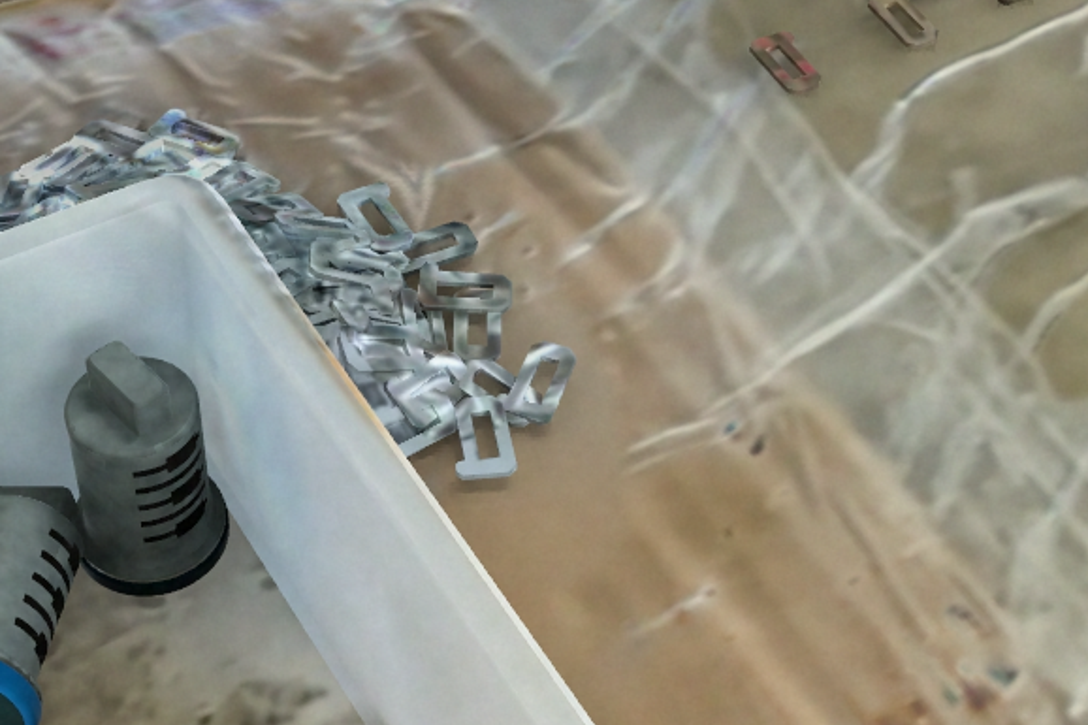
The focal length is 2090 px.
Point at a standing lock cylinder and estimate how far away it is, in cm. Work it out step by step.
Pixel: (130, 458)
Edges: (75, 477), (205, 458)
Size in pixels = √((205 - 75)² + (477 - 458)²) = 131 px
True size ≈ 1.3 cm
Depth = focal length × true size / size in pixels = 2090 × 1.3 / 131 = 20.7 cm
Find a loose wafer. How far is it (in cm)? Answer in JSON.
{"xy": [787, 48], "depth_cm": 29.9}
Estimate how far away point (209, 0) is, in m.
0.294
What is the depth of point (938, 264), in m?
0.277
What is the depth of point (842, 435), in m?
0.256
